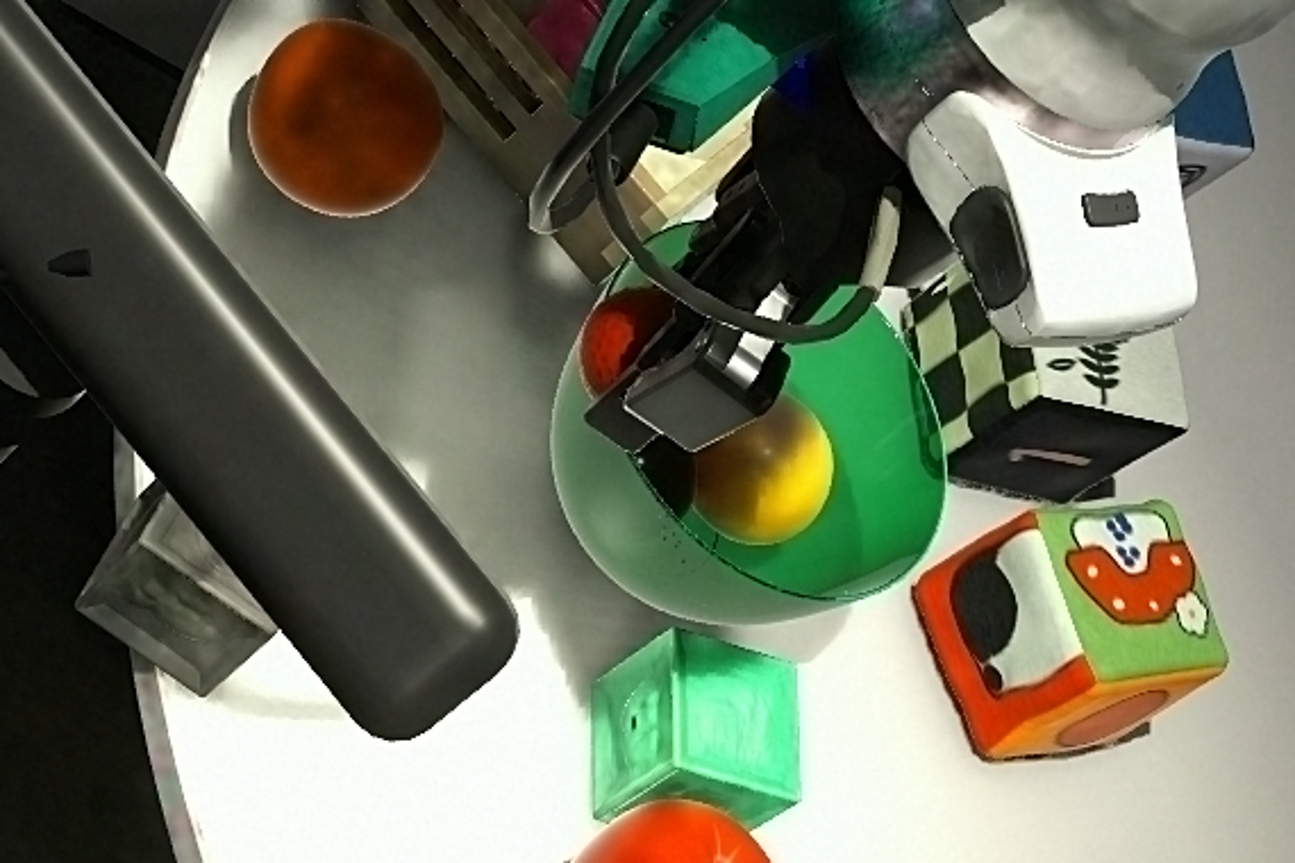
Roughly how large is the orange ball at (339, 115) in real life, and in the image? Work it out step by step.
Actual span: about 7.1 cm
Edges: (273, 50), (413, 189)
Span in the image = sqrt((413 - 273)^2 + (189 - 50)^2) = 197 px
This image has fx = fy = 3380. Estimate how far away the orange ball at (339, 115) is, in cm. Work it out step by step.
Distance from the camera = focal length * actual span / span in the image = 3380 * 7.1 / 197 = 121.8 cm
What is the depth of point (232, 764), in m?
1.123
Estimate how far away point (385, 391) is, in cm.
122.9
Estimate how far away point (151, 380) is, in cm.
51.6
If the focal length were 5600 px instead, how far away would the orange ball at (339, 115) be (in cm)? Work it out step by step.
Distance from the camera = focal length * actual span / span in the image = 5600 * 7.1 / 197 = 201.8 cm
